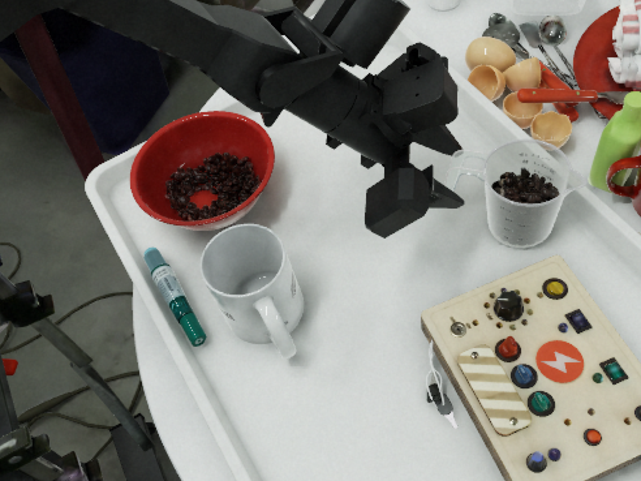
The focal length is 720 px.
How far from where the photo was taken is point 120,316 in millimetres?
1648

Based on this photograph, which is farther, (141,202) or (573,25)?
(573,25)

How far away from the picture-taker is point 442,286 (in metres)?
0.73

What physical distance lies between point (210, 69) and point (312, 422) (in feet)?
1.10

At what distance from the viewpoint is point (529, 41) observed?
35.87 inches

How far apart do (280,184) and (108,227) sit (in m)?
0.20

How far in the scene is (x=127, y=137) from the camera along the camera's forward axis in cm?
192.3

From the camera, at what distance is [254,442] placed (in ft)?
2.19

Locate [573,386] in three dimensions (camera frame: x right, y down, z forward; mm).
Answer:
(218, 126, 619)

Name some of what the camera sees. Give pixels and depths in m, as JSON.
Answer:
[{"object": "wooden switch board toy", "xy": [517, 387], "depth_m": 0.625}, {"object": "marker", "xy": [158, 270], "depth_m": 0.765}, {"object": "green bottle", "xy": [620, 133], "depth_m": 0.702}, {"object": "mug", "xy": [257, 253], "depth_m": 0.727}, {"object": "clear jug", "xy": [545, 158], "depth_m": 0.717}, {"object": "red bowl", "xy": [147, 184], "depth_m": 0.818}]

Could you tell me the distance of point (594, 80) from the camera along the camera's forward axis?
83.6 centimetres

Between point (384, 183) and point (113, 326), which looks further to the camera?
point (113, 326)

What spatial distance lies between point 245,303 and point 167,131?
0.918 ft

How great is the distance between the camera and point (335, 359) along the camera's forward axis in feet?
2.30

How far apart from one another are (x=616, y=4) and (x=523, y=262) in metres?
0.42

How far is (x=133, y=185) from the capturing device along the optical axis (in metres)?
0.79

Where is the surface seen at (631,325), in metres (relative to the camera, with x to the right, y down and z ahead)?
(0.292, 0.080, 0.675)

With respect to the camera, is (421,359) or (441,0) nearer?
(421,359)
